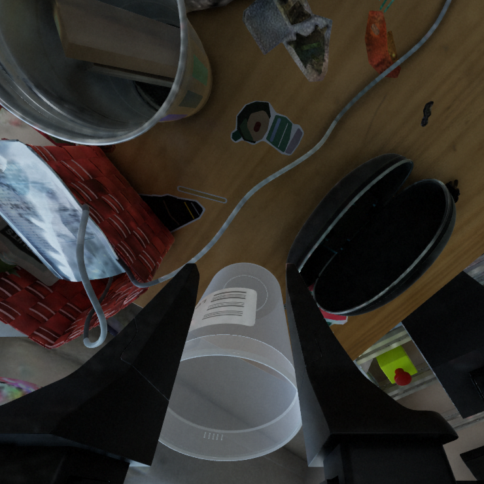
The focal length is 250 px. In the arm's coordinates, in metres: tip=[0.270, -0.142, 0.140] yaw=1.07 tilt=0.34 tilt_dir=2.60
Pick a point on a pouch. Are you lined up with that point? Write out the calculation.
Pouch: at (31, 213)
Spot straight below the gripper: (259, 198)
Error right in the picture ≈ -0.142 m
Error up in the picture ≈ 0.014 m, ignoring height (the point only appears below the landing spot because of the viewpoint)
Picture right, in the arm's axes = (cos(yaw), sin(yaw)) = (cos(1.07), sin(1.07)) = (0.480, 0.877)
Picture up, in the arm's axes = (-sin(yaw), cos(yaw)) = (-0.877, 0.480)
Move = error right × picture right + error up × picture up = -0.142 × (0.480, 0.877) + 0.014 × (-0.877, 0.480) = (-0.080, -0.118) m
New position = tip + move = (0.270, -0.142) + (-0.080, -0.118) = (0.190, -0.260) m
Length of the move = √((-0.080)² + (-0.118)²) = 0.143 m
Lined up (within 0.02 m)? 0.143 ≥ 0.02, so no
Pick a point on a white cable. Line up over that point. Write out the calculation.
White cable: at (379, 77)
Spot straight below the gripper: (259, 198)
Error right in the picture ≈ 0.103 m
Error up in the picture ≈ 0.104 m
Picture right, in the arm's axes = (cos(yaw), sin(yaw)) = (cos(1.07), sin(1.07)) = (0.480, 0.877)
Picture up, in the arm's axes = (-sin(yaw), cos(yaw)) = (-0.877, 0.480)
Move = error right × picture right + error up × picture up = 0.103 × (0.480, 0.877) + 0.104 × (-0.877, 0.480) = (-0.042, 0.140) m
New position = tip + move = (0.270, -0.142) + (-0.042, 0.140) = (0.228, -0.002) m
Length of the move = √((-0.042)² + 0.140²) = 0.146 m
Lined up before the move (within 0.02 m)? 0.146 ≥ 0.02, so no
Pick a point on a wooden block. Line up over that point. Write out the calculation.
Wooden block: at (123, 42)
Spot straight below the gripper: (259, 198)
Error right in the picture ≈ -0.068 m
Error up in the picture ≈ 0.108 m
Picture right, in the arm's axes = (cos(yaw), sin(yaw)) = (cos(1.07), sin(1.07)) = (0.480, 0.877)
Picture up, in the arm's axes = (-sin(yaw), cos(yaw)) = (-0.877, 0.480)
Move = error right × picture right + error up × picture up = -0.068 × (0.480, 0.877) + 0.108 × (-0.877, 0.480) = (-0.127, -0.008) m
New position = tip + move = (0.270, -0.142) + (-0.127, -0.008) = (0.143, -0.150) m
Length of the move = √((-0.127)² + (-0.008)²) = 0.127 m
Lined up before the move (within 0.02 m)? 0.127 ≥ 0.02, so no
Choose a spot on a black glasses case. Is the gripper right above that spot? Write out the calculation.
Black glasses case: at (397, 241)
Spot straight below the gripper: (259, 198)
Error right in the picture ≈ 0.138 m
Error up in the picture ≈ -0.037 m
Picture right, in the arm's axes = (cos(yaw), sin(yaw)) = (cos(1.07), sin(1.07)) = (0.480, 0.877)
Picture up, in the arm's axes = (-sin(yaw), cos(yaw)) = (-0.877, 0.480)
Move = error right × picture right + error up × picture up = 0.138 × (0.480, 0.877) + (-0.037) × (-0.877, 0.480) = (0.099, 0.103) m
New position = tip + move = (0.270, -0.142) + (0.099, 0.103) = (0.369, -0.039) m
Length of the move = √(0.099² + 0.103²) = 0.143 m
Lined up (within 0.02 m)? 0.143 ≥ 0.02, so no
